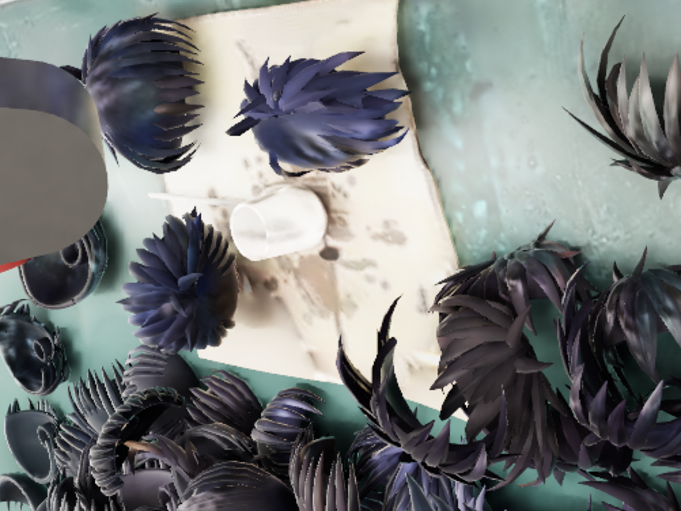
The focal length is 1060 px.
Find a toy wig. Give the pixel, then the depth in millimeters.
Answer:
(185,291), 443 millimeters

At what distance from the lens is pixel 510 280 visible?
0.346 metres

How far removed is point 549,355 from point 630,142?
9.5 centimetres

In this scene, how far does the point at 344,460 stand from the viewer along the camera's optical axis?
46.7 cm

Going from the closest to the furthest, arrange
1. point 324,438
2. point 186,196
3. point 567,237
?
point 567,237 < point 324,438 < point 186,196

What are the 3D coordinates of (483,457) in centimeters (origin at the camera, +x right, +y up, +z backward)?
(4.1, -5.8, -30.4)

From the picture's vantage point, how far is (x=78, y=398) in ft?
1.888

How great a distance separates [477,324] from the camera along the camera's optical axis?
34.1 centimetres

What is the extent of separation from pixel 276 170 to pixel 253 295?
0.099 meters

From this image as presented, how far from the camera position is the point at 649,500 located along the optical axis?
34.1 centimetres

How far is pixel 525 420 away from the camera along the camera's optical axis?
33.3 cm

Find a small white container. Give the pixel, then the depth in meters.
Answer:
(290, 230), 0.419 meters

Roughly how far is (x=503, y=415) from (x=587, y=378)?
0.106 feet

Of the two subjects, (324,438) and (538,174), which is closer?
(538,174)

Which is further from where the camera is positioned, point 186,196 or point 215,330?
point 186,196

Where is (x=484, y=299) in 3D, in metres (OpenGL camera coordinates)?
(0.048, -0.015, -0.354)

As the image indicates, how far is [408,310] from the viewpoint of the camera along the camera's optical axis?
411 millimetres

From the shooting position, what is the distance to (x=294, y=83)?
14.33 inches

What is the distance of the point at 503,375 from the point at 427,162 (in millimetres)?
92
